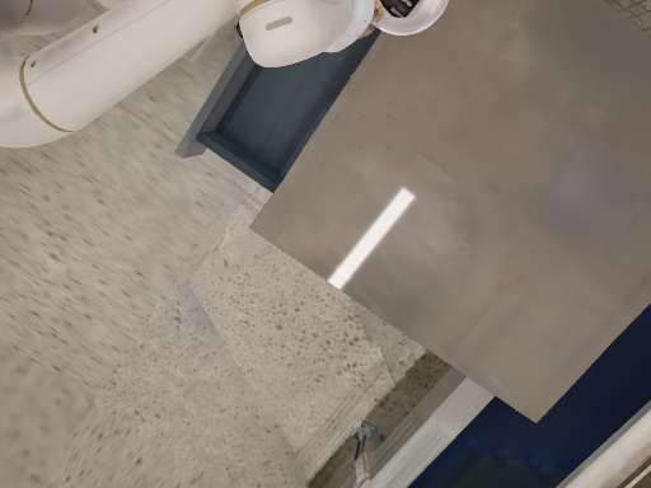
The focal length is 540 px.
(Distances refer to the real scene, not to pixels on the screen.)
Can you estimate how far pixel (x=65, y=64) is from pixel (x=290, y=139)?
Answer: Close to 60.7 cm.
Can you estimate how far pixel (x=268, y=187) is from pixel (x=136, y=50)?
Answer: Close to 53.5 cm.
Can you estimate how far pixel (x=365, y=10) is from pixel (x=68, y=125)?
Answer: Close to 35.5 cm.
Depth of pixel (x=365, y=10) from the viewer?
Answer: Looks like 61.0 cm.
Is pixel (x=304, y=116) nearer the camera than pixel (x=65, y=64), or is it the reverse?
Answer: Pixel (x=65, y=64).
